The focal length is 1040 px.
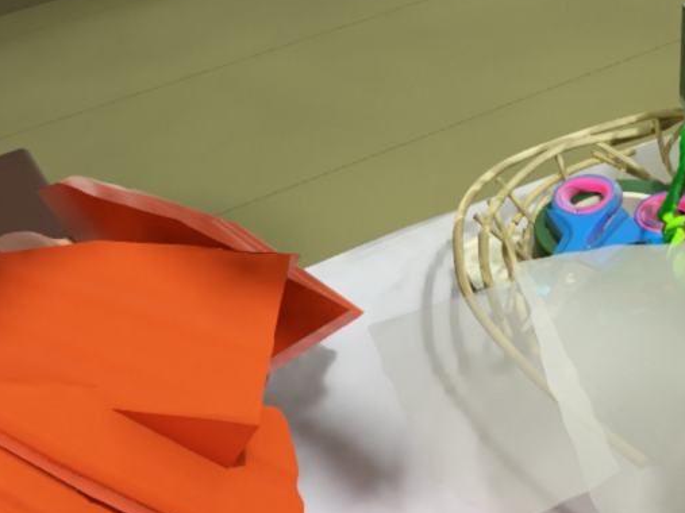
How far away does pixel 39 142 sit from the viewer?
83.10 inches

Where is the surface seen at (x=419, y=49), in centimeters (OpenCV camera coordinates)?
(16.5, -44.3, 222.6)

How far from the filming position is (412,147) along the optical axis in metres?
1.86

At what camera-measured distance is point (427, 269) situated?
524 millimetres

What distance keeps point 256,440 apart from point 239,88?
1901 mm

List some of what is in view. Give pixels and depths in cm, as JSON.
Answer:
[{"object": "open weave cane basket", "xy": [674, 232], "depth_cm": 42.3}]

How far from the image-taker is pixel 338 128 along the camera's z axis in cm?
196.4

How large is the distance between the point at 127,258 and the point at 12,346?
0.05 m

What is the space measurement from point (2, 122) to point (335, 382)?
1.93 metres

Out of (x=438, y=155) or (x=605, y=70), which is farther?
(x=605, y=70)

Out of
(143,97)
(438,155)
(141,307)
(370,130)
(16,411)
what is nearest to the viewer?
(16,411)

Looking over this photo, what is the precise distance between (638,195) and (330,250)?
3.701 feet

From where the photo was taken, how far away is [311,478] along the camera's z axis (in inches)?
16.33

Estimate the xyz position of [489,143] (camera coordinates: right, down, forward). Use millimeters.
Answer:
(259, -199, 1827)

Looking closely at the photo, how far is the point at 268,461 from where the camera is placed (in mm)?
343

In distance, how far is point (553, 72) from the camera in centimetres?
203.3

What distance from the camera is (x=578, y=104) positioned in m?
1.90

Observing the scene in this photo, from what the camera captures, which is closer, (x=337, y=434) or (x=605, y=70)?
(x=337, y=434)
